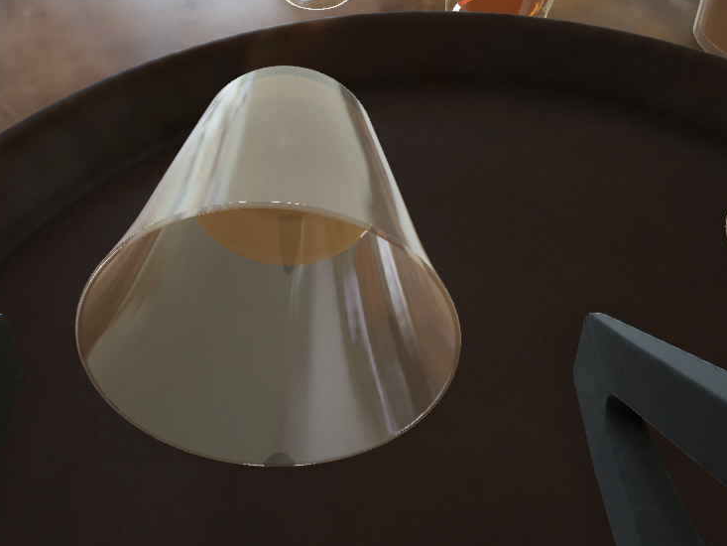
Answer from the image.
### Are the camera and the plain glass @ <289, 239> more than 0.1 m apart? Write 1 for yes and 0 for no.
1

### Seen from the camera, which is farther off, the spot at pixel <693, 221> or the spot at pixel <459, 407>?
The spot at pixel <693, 221>.

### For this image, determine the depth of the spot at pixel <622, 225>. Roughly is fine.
About 0.22 m.

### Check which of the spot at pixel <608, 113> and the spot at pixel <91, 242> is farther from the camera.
The spot at pixel <608, 113>.

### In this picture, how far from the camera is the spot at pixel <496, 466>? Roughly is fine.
About 0.17 m.

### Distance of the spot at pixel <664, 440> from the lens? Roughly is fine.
About 0.18 m.

